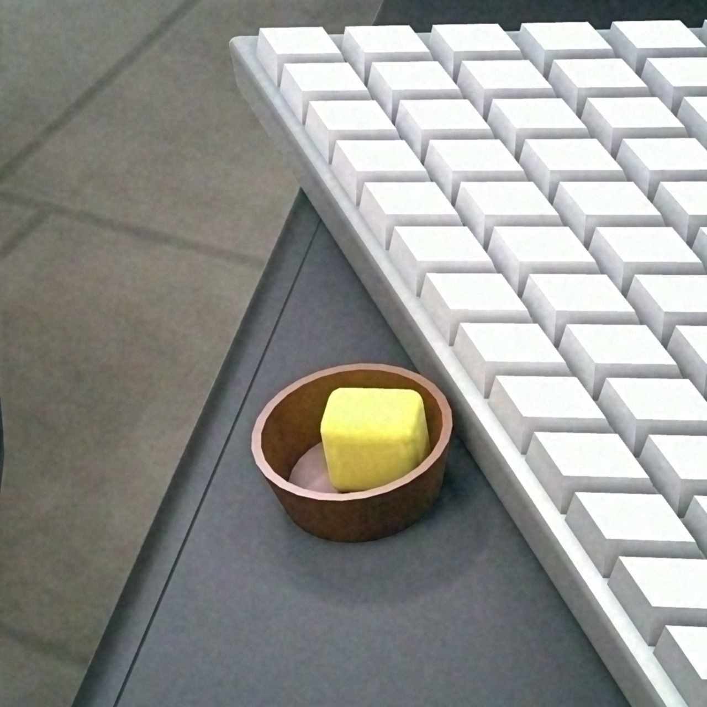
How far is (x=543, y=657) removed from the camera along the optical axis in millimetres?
431

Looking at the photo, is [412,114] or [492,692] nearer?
[492,692]

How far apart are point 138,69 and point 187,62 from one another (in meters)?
0.035

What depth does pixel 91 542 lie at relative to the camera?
1.212 meters

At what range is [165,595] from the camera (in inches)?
18.01

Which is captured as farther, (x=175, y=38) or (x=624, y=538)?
(x=175, y=38)

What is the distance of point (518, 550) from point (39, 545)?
0.791m

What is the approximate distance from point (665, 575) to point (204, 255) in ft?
3.302

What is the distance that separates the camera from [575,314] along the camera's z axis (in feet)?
1.531

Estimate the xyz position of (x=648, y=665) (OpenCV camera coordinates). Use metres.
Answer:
(0.053, 0.056, 0.402)

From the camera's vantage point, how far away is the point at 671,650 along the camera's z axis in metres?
0.395

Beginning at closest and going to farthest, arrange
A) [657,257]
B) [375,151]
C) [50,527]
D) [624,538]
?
[624,538], [657,257], [375,151], [50,527]

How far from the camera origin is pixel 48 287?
1.393m

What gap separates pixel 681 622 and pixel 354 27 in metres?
0.216

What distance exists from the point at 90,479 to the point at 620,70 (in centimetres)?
76.1

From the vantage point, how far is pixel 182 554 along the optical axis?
0.466 m

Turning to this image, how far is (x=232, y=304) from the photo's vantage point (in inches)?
53.30

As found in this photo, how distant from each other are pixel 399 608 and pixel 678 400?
2.70 inches

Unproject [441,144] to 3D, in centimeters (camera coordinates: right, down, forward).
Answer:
(2.0, -4.8, 51.9)

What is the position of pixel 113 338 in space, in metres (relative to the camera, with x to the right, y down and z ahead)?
(-0.144, -0.009, 1.345)

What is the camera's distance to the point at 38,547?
3.985 ft

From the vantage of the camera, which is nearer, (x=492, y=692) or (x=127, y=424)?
(x=492, y=692)

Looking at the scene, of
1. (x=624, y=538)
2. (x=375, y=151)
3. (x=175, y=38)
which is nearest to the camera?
(x=624, y=538)
